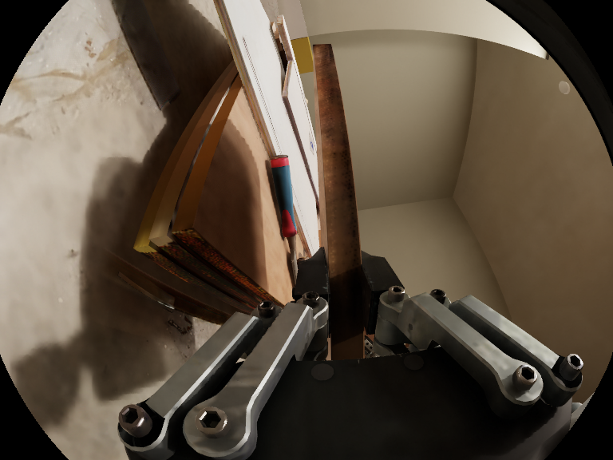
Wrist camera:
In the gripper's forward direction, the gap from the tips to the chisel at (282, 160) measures 23 cm.
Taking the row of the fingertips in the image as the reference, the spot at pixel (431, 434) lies below it.
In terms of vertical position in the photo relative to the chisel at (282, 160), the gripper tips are further down.
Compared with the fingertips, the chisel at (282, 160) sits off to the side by 6 cm left.
